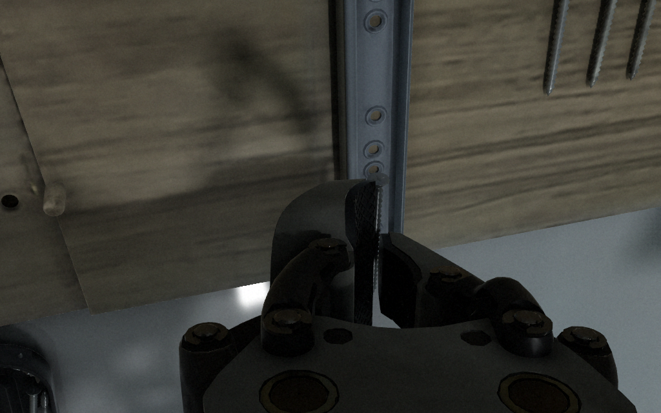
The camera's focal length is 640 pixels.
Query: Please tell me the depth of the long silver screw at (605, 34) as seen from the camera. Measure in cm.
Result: 21.1 centimeters
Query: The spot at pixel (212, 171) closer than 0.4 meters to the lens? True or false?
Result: True
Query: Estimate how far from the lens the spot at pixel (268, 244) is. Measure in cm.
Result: 23.1 centimeters
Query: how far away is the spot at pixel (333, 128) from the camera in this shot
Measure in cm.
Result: 21.0 centimeters
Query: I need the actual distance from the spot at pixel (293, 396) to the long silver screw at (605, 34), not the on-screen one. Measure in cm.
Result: 16.8 centimeters
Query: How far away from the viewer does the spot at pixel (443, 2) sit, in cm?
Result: 19.4 centimeters
